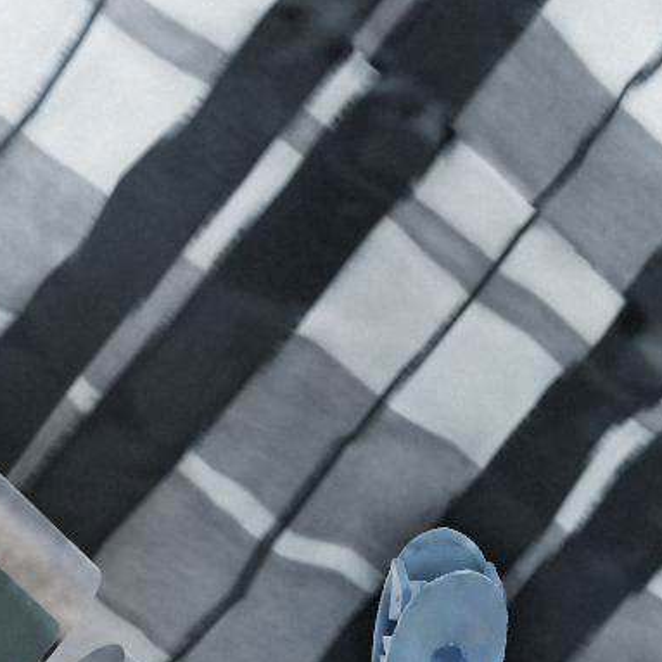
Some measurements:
Judge whether the blue hair clip seen at (438, 638) lies more than 5 cm away from the camera. Return a boolean.
True

What's the distance to pixel (591, 135) from the camera position?
Depth: 15.0 cm.

Estimate how far from the lens pixel (260, 451) is.
It's about 14.4 cm away.

please estimate depth for pixel (144, 400)
I'd estimate 14.2 cm.

